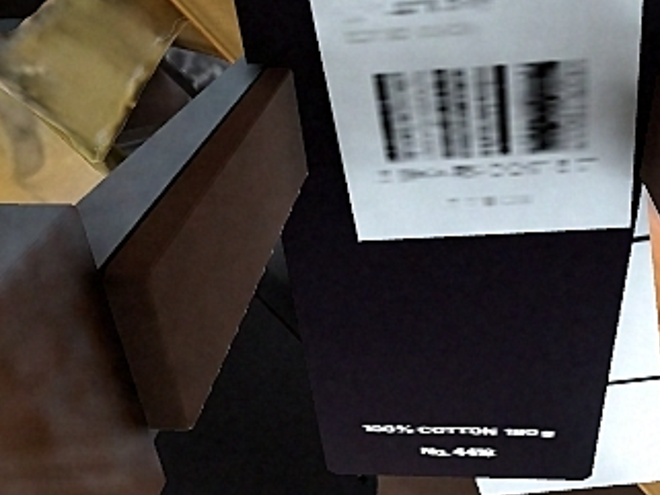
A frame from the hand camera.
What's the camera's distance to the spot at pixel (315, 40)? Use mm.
73 millimeters
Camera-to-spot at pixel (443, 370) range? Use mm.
106 millimeters
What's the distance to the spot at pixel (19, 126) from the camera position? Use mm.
246 millimeters
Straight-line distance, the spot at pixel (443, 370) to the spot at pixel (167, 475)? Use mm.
840 millimeters
